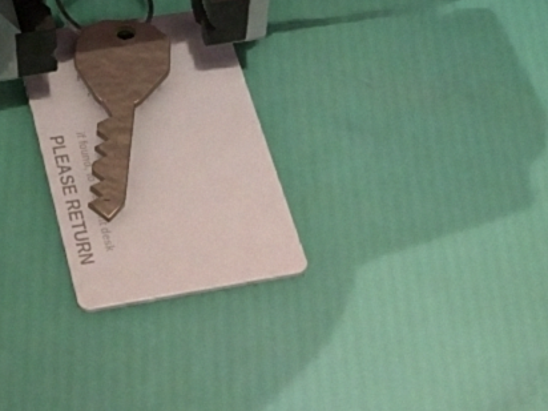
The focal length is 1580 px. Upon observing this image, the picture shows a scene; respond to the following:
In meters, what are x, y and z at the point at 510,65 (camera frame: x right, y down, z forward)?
(0.062, -0.036, 0.413)

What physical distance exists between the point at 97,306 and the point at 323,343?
2.03 inches

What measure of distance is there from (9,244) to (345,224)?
7.9 centimetres

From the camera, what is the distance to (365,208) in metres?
0.380

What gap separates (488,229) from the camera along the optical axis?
37.9 centimetres

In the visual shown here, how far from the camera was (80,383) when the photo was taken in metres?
0.344

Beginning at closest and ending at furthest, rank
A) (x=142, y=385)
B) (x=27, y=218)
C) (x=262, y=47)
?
(x=142, y=385)
(x=27, y=218)
(x=262, y=47)

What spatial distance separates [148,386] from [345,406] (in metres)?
0.043

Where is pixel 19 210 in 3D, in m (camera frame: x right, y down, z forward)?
(-0.060, 0.001, 0.371)

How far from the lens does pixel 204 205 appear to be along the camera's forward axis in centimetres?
37.3

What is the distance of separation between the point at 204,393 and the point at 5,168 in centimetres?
7.8

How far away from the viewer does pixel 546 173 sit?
39.2 centimetres

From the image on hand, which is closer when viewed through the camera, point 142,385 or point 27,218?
point 142,385

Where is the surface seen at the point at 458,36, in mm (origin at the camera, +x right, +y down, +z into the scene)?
(49, -45, 418)

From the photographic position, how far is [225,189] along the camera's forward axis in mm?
377

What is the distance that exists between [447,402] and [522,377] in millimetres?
19

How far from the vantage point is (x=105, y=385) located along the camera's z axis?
34.4 centimetres

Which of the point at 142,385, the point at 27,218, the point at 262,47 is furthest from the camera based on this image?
the point at 262,47

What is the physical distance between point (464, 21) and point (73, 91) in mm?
107

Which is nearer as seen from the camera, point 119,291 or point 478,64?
point 119,291

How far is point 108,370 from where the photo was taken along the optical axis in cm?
34.7

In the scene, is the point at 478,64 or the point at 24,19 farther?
the point at 478,64

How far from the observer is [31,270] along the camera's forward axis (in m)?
0.361
